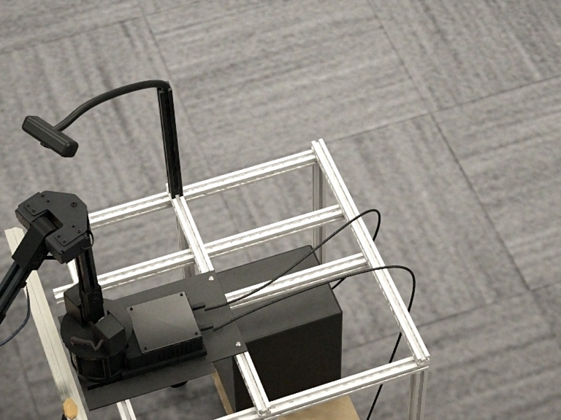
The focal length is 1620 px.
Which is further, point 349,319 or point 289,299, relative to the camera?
point 349,319

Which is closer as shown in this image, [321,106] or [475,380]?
[475,380]

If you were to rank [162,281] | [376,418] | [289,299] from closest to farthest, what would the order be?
[289,299] < [376,418] < [162,281]

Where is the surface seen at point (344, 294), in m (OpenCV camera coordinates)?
(0.128, 0.171, 3.251)

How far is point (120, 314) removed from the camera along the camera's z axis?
2.392 m

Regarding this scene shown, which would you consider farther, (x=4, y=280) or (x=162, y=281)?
(x=162, y=281)

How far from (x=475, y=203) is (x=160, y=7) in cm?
90.2

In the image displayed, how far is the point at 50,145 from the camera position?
7.361 feet

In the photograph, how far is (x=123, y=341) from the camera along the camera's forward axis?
234.6 cm

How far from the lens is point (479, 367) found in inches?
123.64

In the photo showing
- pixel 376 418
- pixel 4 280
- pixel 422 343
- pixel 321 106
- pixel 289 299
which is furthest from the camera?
pixel 321 106

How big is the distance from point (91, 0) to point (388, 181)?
868 millimetres

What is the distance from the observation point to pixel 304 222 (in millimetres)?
2637

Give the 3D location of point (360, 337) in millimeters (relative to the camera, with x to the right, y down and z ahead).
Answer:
(158, 251, 3189)

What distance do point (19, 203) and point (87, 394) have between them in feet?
3.502

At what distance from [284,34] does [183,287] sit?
128.2 centimetres

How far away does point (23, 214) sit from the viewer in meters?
2.130

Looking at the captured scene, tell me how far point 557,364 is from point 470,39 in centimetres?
87.5

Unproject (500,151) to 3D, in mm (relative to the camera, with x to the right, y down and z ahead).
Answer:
(472, -126, 3472)

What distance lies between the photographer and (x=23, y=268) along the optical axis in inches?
83.78

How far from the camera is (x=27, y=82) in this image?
3.619m

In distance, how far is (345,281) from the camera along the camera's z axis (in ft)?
10.734

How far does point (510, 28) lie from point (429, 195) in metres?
0.527
